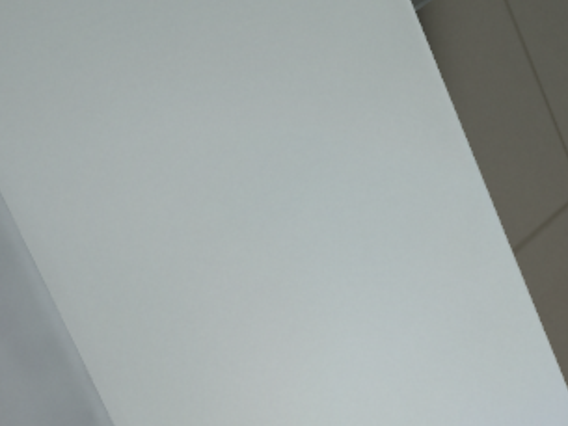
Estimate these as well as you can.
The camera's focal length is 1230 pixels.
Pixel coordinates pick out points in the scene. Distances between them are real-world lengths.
Measured point to point, point (4, 244) and point (51, 419) are 0.059 meters apart.
From point (0, 283) to point (21, 393) it is 0.036 meters.
The z-distance from the camera to point (51, 419) is 0.409 meters.
Point (21, 393) has a depth from the camera of 0.403 meters.
Along the camera's viewing axis, point (40, 413) is 0.407 meters out.
Judging by eye, point (0, 283) is 0.404 meters from the camera.
The camera's distance to point (4, 244) comes out to 0.407 meters.
The depth at point (2, 307) is 0.403 meters.
